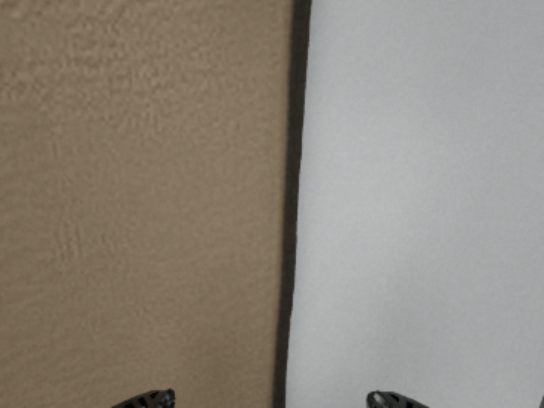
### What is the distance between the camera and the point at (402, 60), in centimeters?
23.5 centimeters

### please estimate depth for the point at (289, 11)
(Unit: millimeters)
196 millimeters

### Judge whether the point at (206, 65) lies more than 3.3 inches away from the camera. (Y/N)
Y

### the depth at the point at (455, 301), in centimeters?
31.9 centimeters

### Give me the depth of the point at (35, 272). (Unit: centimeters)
20.6 centimeters

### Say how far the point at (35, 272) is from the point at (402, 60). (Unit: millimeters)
171 millimeters

